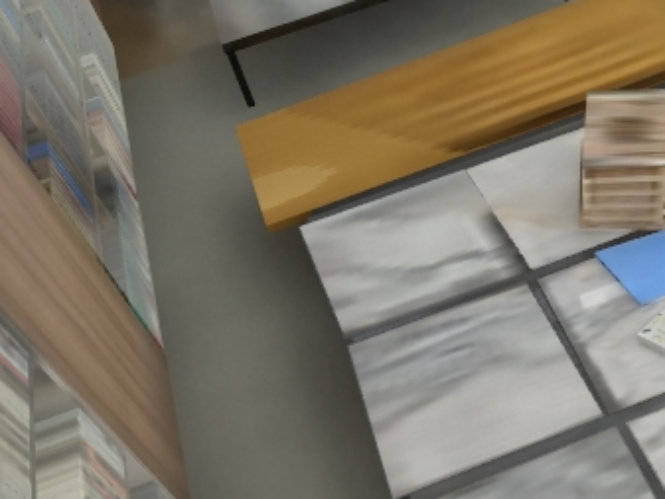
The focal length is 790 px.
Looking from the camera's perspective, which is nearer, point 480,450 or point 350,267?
point 480,450

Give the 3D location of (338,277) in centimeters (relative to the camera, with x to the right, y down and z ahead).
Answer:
(2.3, 9.4, 265.9)

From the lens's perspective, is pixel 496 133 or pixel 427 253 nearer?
pixel 427 253

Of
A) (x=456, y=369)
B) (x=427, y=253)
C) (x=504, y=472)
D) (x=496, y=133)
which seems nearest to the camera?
(x=504, y=472)

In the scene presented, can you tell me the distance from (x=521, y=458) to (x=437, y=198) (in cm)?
106.2

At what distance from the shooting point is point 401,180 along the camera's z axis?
2.98m

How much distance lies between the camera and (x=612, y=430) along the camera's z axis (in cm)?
203.7

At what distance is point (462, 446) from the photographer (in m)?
2.12

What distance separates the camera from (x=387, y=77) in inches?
134.96

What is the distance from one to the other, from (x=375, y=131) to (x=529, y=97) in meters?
0.62

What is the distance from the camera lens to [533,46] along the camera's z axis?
3.34m

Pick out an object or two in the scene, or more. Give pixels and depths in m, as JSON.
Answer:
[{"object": "blue folder", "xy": [660, 271], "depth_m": 2.334}, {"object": "wooden lattice model", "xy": [620, 150], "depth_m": 2.365}]

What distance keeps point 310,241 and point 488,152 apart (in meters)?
0.76

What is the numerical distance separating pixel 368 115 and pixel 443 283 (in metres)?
1.02

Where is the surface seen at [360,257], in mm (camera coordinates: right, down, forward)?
(97, 28, 2696)

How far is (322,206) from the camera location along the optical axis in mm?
2986

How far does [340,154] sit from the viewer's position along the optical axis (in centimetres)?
315.9

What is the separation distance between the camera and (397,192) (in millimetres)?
2870
